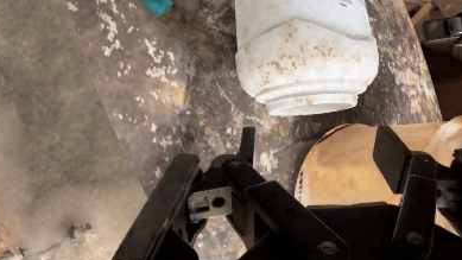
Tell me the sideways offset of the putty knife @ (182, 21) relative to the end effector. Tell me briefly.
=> 10.8 cm to the left or so.
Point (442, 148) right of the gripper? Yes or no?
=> Yes
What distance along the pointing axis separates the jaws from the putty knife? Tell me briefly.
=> Approximately 13.1 cm.
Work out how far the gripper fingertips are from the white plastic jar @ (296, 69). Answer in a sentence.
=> I estimate 6.7 cm.
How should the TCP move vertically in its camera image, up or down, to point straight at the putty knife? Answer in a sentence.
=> Shift up, then it points at the putty knife.
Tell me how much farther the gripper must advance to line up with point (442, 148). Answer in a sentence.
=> Point (442, 148) is 2.8 cm ahead.
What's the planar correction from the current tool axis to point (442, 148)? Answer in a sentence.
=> It's 11.1 cm to the right and 2.7 cm down in the gripper's frame.
